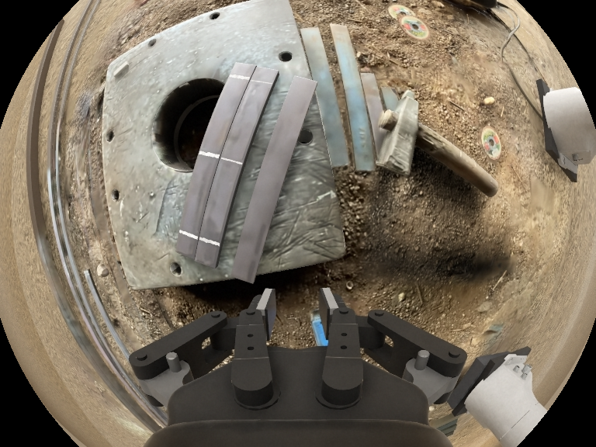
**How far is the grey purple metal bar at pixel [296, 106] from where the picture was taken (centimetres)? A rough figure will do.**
It's about 19cm away.

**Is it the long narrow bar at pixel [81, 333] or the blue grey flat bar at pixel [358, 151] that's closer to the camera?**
The blue grey flat bar is nearer.

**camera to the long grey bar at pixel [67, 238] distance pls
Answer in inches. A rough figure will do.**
11in from the camera.

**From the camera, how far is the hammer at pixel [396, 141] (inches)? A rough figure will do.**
9in or so.

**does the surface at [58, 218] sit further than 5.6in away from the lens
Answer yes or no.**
yes

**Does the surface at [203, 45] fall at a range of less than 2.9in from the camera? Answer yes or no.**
no

